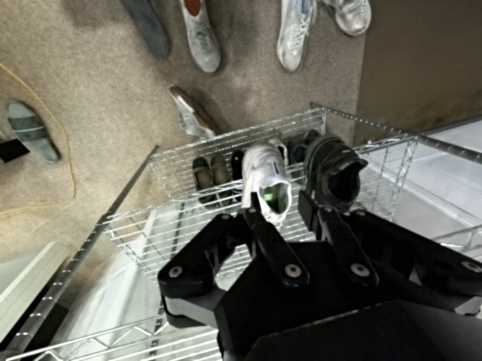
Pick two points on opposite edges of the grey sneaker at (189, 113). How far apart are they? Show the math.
Physical span ≈ 13.5 cm
Edge pixels: (178, 123), (200, 105)
Apparent span = √((200 - 178)² + (123 - 105)²) = 28 px
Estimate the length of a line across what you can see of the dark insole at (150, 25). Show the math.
Physical span ≈ 9.9 cm
Edge pixels: (137, 32), (159, 21)
Apparent span = √((159 - 137)² + (32 - 21)²) = 25 px
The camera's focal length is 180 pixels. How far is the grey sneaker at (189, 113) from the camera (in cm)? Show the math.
Depth = focal length · physical span / apparent span = 180 · 13.5 / 28 = 86.8 cm
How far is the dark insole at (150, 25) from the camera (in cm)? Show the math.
Depth = focal length · physical span / apparent span = 180 · 9.9 / 25 = 71.3 cm
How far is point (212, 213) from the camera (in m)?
1.03
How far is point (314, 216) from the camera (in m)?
0.13
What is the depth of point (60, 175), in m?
0.96
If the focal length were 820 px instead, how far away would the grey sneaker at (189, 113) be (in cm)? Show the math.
Depth = focal length · physical span / apparent span = 820 · 13.5 / 28 = 395.4 cm
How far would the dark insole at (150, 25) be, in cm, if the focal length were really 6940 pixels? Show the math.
Depth = focal length · physical span / apparent span = 6940 · 9.9 / 25 = 2748.2 cm
